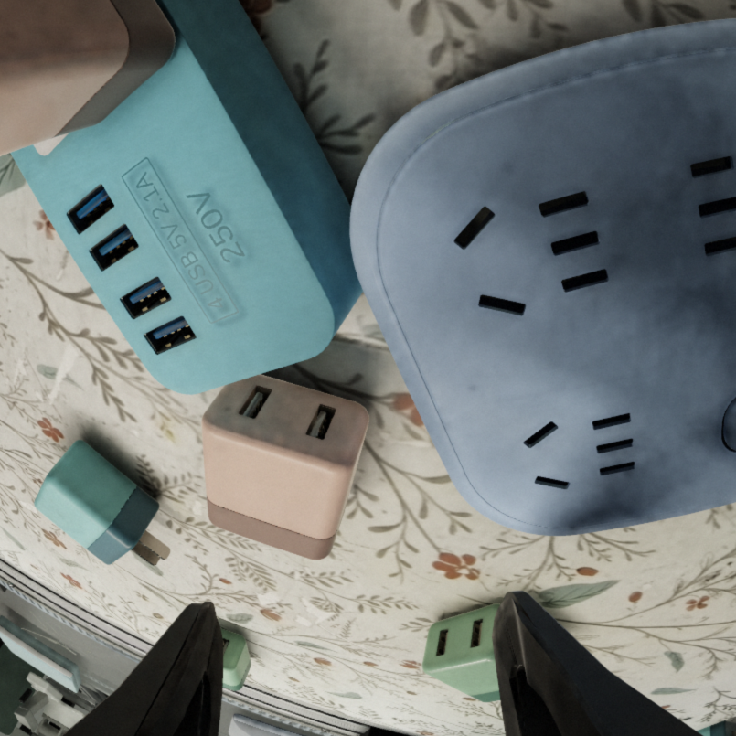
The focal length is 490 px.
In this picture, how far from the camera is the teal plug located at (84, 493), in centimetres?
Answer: 16.0 centimetres
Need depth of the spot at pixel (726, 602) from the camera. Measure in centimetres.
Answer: 15.1 centimetres
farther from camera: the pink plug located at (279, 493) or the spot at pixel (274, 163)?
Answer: The pink plug located at (279, 493)
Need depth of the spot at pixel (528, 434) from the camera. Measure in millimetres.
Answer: 89 millimetres
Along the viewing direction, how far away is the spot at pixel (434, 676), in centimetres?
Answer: 17.1 centimetres
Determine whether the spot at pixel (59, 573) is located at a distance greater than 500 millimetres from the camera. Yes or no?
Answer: No
